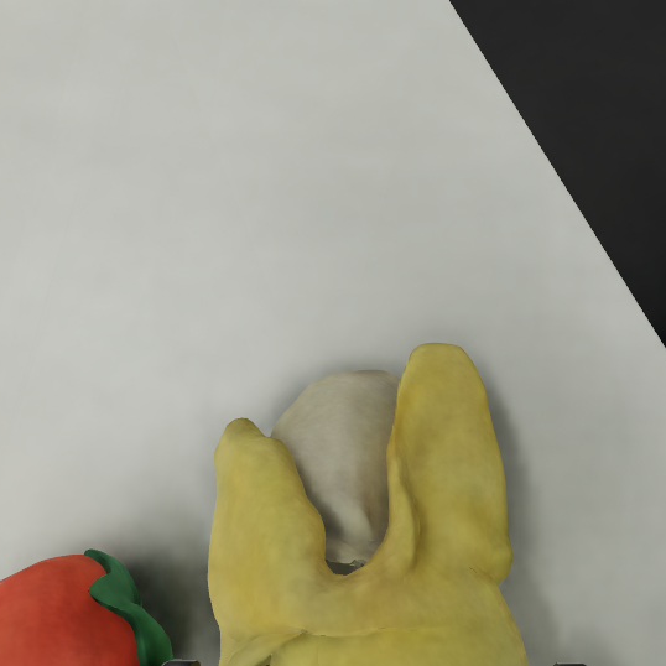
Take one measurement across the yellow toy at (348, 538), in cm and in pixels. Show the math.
True size ≈ 6.3 cm
Opposite edges: (209, 551), (507, 525)
Apparent size = √((507 - 209)² + (551 - 525)²) = 299 px
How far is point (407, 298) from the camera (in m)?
0.14
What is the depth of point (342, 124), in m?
0.16
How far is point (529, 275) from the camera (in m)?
0.14
